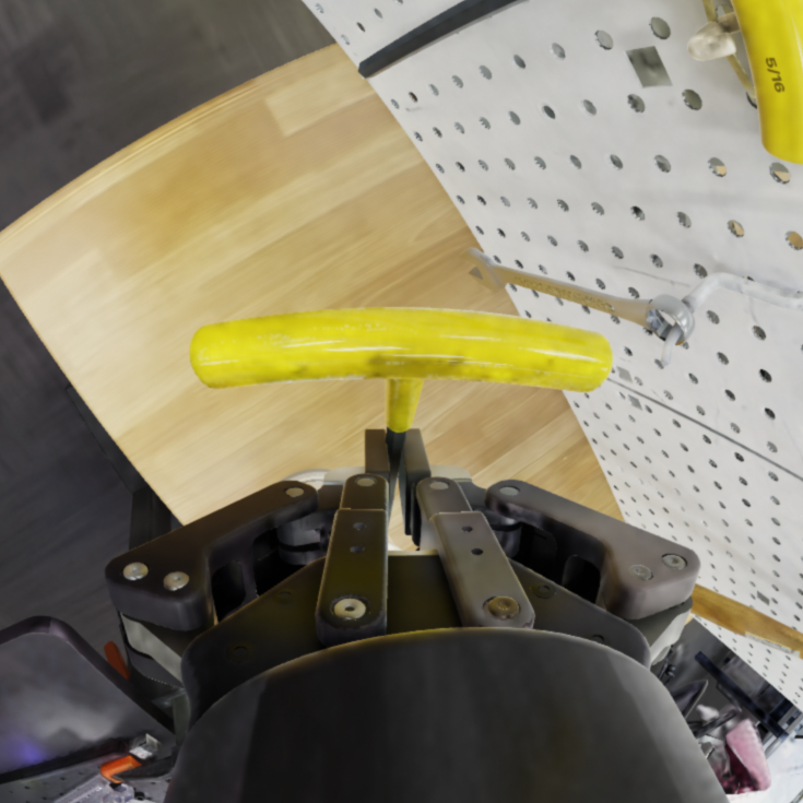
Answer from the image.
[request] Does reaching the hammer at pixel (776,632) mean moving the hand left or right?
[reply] right
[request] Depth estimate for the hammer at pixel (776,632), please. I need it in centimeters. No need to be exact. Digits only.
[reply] 26
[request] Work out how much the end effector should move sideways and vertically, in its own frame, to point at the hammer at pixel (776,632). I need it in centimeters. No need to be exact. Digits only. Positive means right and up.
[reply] (26, -15)
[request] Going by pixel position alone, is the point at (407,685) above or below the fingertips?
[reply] below
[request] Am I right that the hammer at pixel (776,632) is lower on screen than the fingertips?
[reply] yes
